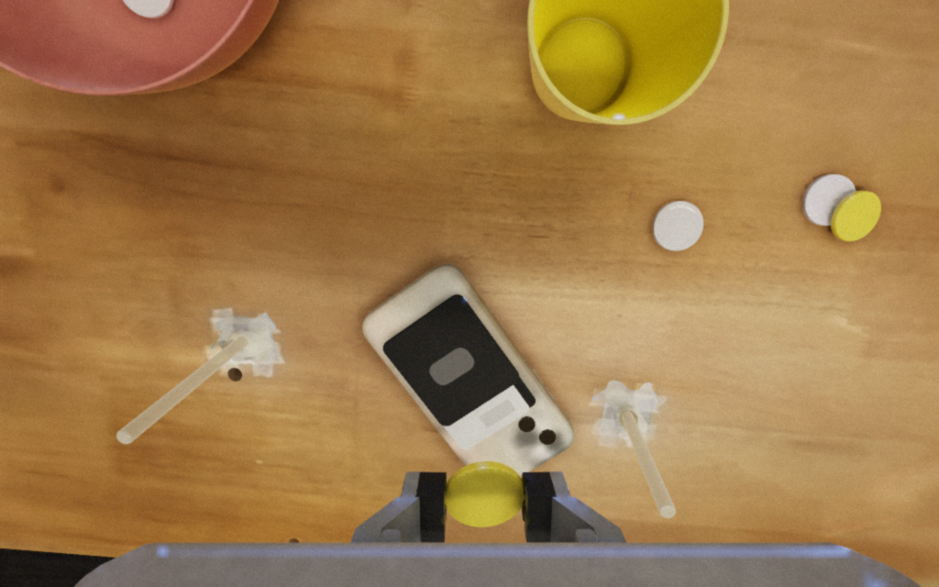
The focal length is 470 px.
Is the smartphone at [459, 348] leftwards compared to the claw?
yes
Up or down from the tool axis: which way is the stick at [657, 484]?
down
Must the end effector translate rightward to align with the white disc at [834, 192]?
yes
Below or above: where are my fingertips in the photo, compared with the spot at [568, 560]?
above
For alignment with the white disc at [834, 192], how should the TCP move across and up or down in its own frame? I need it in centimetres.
right 20.6 centimetres, then up 10.8 centimetres
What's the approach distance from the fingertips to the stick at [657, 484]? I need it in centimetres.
4.9 centimetres
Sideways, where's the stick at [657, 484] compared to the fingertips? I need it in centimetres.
right 8.6 centimetres
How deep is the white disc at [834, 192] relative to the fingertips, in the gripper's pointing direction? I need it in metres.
0.122 metres
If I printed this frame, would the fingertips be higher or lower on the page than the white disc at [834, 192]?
lower
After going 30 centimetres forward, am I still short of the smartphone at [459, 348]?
no
